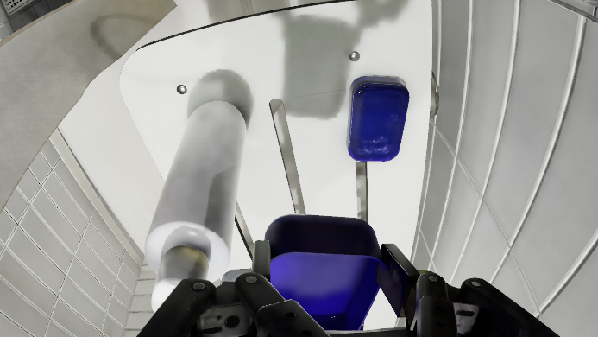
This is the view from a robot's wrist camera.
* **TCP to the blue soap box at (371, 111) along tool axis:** 19 centimetres
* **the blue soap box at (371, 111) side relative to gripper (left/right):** right
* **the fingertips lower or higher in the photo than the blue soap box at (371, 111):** lower
